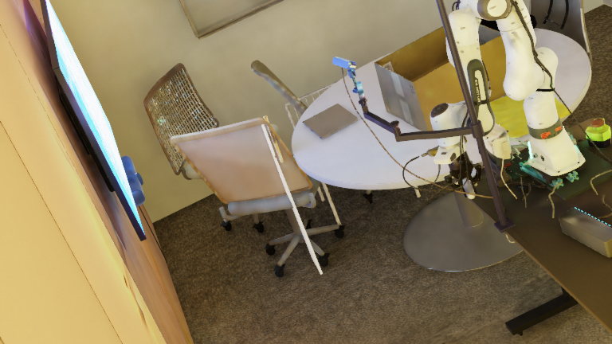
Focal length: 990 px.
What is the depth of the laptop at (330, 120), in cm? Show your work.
Actual size ≈ 20.2 cm
Endpoints: (311, 131), (349, 111)
Size in the image = √((349 − 311)² + (131 − 111)²) = 43 px
Distance from the camera = focal length × actual size ÷ size in the image = 990 × 20.2 ÷ 43 = 465.1 cm
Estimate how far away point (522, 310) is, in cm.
414.9
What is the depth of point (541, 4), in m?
4.964
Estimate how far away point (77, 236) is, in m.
2.421
